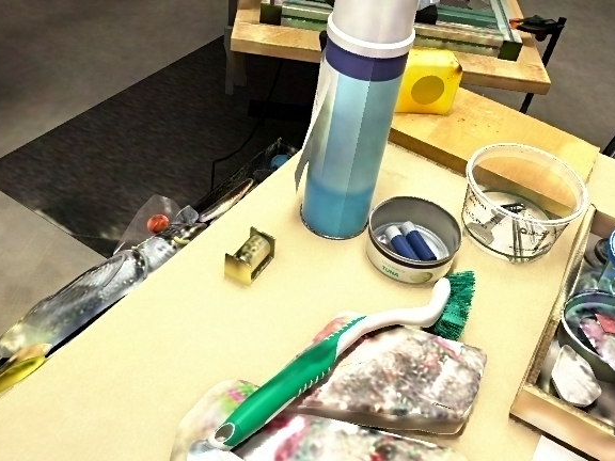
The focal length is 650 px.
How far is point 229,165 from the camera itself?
208.7 cm

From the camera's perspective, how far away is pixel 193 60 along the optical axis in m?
2.508

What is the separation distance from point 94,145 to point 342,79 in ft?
5.701

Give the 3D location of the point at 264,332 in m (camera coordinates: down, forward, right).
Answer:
(0.083, 0.529, -0.035)

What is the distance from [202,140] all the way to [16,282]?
2.473 ft

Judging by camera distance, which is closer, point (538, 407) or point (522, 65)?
point (538, 407)

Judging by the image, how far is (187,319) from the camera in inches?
20.84

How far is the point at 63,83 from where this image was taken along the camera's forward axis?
2313 mm

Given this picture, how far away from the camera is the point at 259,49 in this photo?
1199mm

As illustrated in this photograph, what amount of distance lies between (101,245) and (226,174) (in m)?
0.459

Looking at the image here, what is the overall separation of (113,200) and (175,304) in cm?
146.3

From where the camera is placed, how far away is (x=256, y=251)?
22.05 inches

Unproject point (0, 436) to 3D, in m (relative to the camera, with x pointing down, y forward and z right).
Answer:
(0.138, 0.444, -0.205)

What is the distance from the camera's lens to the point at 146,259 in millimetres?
724

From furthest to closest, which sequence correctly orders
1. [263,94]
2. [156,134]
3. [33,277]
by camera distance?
[263,94]
[156,134]
[33,277]

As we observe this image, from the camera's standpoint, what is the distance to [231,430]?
0.416 meters

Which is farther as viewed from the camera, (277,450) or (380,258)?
(380,258)
